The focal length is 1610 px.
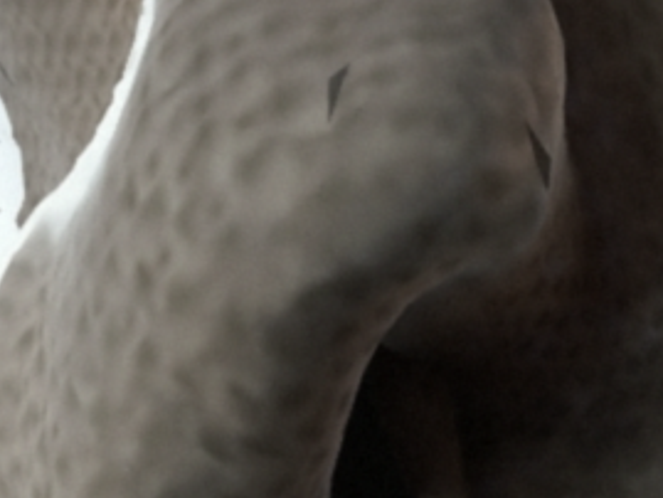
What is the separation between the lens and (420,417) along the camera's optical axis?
180 mm

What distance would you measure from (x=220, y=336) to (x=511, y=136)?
0.028 m

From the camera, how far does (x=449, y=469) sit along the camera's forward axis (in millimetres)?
175

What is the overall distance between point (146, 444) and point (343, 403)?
0.67 inches

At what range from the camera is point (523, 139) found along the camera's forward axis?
0.127m

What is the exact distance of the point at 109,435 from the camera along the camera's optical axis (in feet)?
0.444

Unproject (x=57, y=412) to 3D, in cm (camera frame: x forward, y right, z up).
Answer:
(14.2, -2.3, -1.4)

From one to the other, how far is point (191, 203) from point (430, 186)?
0.76 inches

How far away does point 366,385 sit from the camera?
0.196 meters

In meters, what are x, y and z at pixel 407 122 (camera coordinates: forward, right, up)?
(0.122, 0.006, 0.010)

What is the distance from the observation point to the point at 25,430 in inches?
5.88

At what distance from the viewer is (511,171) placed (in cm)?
12.6

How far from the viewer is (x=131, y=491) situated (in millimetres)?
136

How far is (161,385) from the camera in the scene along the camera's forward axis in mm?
131

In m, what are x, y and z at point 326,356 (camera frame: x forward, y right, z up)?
(0.130, 0.000, -0.009)
